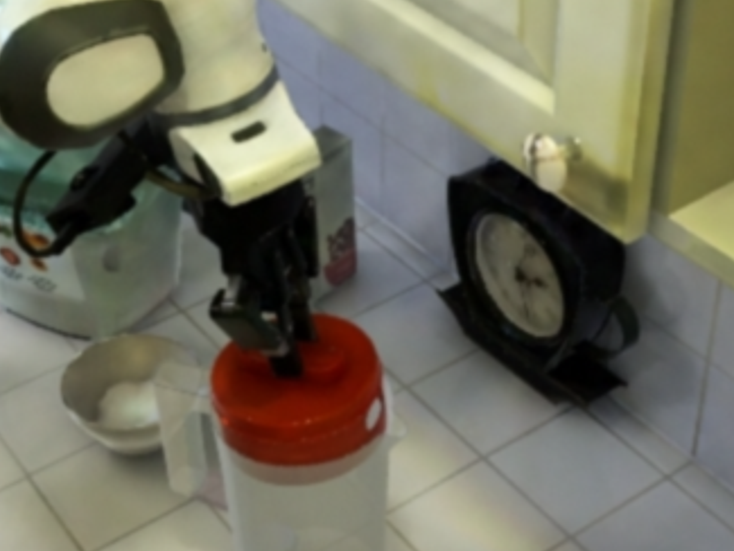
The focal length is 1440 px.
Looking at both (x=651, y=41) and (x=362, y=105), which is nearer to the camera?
(x=651, y=41)

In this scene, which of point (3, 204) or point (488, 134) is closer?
point (488, 134)

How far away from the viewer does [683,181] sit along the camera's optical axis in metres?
0.727

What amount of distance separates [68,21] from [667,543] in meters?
0.691

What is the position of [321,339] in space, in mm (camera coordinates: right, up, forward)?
(-33, -46, 1047)

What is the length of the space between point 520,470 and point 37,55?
0.654 m

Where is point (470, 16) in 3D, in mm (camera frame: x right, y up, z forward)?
(56, 139, 771)

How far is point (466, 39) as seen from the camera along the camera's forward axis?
789mm

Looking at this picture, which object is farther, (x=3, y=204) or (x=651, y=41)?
(x=3, y=204)

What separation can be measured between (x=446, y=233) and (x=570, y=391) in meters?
0.240

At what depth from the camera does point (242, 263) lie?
3.043 ft

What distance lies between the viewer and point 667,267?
3.954 feet

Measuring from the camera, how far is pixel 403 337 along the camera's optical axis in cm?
141.3

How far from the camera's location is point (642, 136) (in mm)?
703

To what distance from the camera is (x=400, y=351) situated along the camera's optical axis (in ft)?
4.587

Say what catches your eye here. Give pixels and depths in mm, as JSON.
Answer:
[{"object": "red lidded container", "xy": [351, 369], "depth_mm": 1020}, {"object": "black clock", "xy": [561, 305], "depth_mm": 1276}]

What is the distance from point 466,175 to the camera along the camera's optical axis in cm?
131.3

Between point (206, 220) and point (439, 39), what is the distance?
21.2 cm
